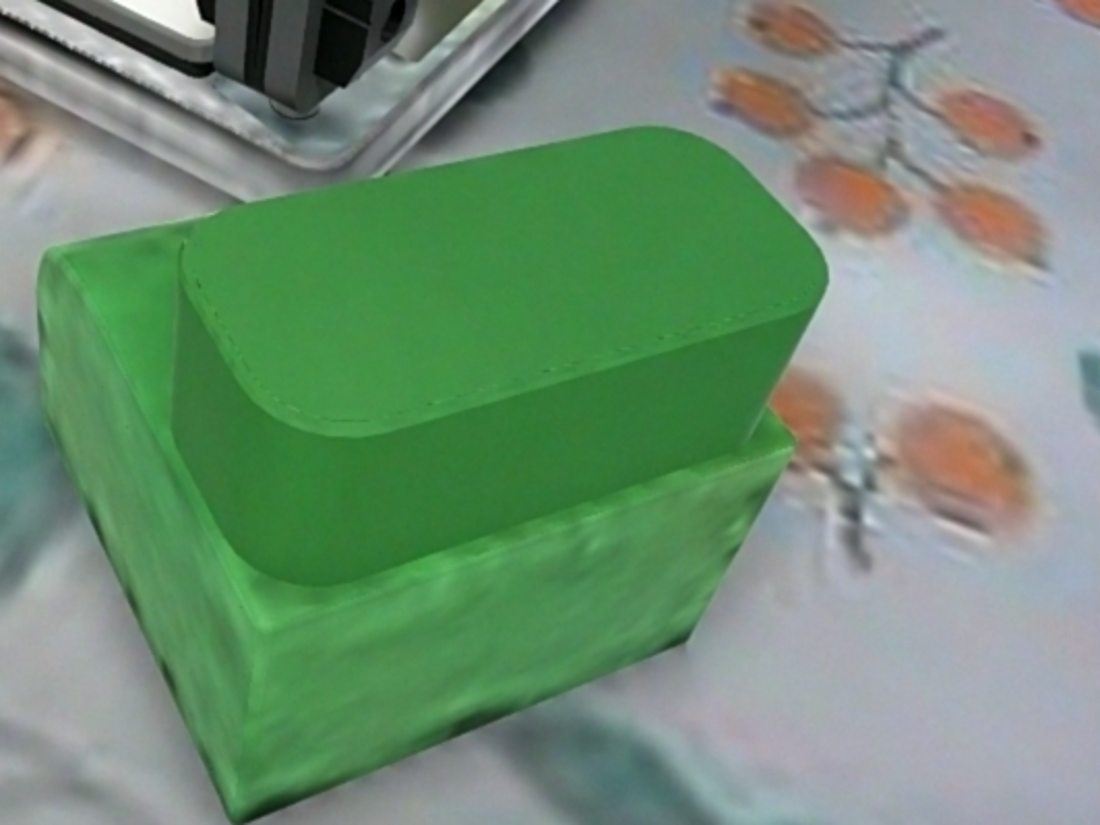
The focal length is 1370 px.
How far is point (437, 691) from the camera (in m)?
0.14
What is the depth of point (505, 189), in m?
0.13
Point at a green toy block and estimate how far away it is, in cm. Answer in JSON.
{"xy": [482, 356], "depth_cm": 11.3}
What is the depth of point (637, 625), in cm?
15.8
